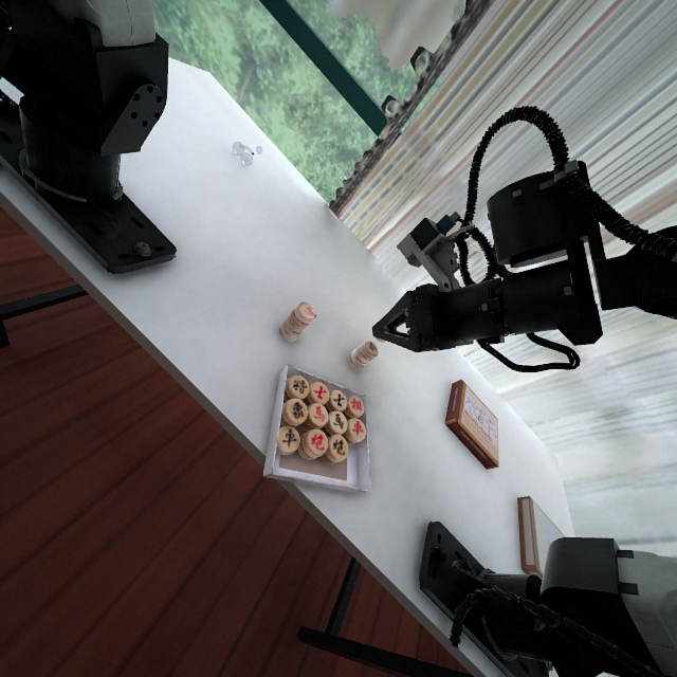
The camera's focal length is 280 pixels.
Q1. Estimate the distance between the camera and the surface at column 337, row 388. I need it in cm.
A1. About 33.8 cm.

Q2. Need depth of the flat rectangular box seen at column 463, row 421 from the camera. I need it in cm.
A2. About 46.9 cm.

Q3. Distance of the surface at column 523, row 508 relative to the flat rectangular box seen at column 463, row 421 (cm)?
A3. About 17.5 cm.

Q4. camera to the surface at column 529, row 663 distance pls
I need it in cm.
A4. About 30.1 cm.

